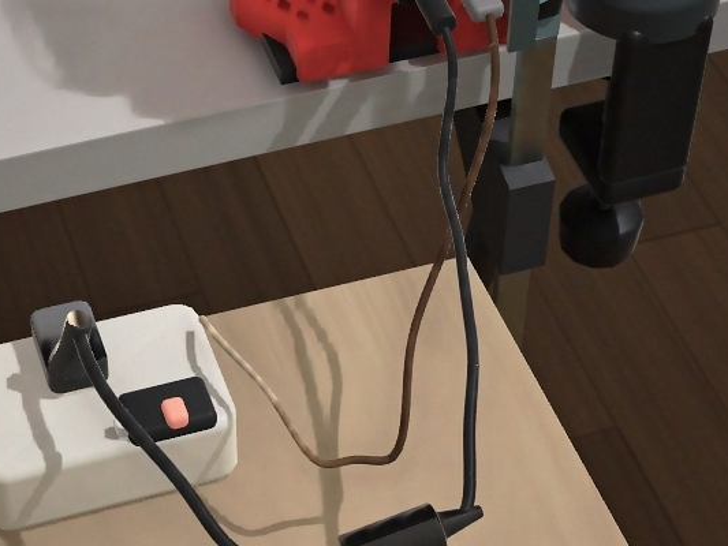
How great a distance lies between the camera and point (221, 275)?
1.82 metres

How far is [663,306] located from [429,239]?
0.707 feet

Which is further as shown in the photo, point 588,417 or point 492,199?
point 588,417

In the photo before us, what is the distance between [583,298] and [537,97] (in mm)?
1077

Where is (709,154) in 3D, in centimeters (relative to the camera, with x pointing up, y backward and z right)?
(11.0, -194.1, 32.3)

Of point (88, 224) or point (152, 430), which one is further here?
point (88, 224)

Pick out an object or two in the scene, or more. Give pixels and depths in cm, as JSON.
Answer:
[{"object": "black cable", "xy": [467, 425], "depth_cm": 62.2}, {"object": "brown cable", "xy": [445, 243], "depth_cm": 68.2}]

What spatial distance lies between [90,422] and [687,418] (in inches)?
43.75

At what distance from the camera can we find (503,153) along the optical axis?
2.511 ft

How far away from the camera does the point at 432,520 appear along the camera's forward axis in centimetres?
60.3

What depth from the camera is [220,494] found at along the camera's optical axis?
682 millimetres

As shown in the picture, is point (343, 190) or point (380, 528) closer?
point (380, 528)

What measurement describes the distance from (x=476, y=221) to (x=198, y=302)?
1003 mm

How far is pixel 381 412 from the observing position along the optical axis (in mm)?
709

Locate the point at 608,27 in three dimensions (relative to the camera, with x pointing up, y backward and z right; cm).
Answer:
(8.8, -74.6, 8.8)

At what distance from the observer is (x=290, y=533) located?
672 mm

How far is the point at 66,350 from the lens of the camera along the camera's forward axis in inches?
25.85

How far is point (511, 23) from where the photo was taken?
27.69 inches
